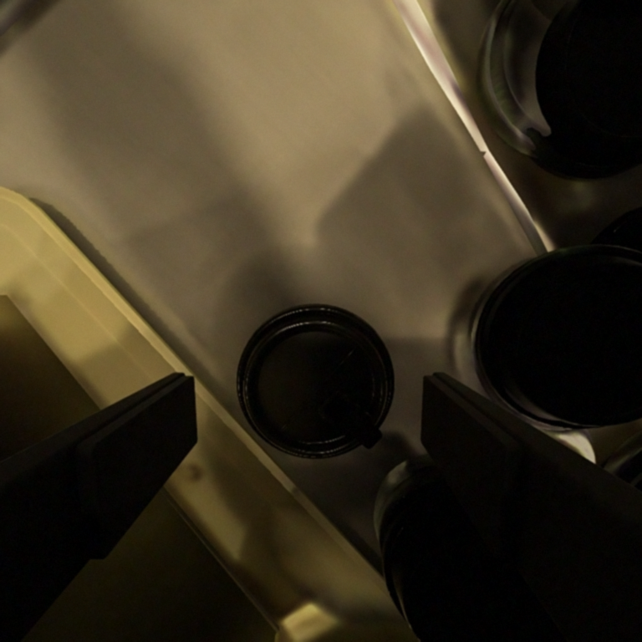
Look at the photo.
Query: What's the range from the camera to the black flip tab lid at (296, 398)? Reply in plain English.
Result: That's 0.157 metres.
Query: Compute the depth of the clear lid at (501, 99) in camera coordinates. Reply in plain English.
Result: About 0.140 metres.
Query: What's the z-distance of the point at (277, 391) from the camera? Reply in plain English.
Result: 0.157 metres.
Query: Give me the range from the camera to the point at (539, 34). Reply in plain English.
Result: Around 0.132 metres.
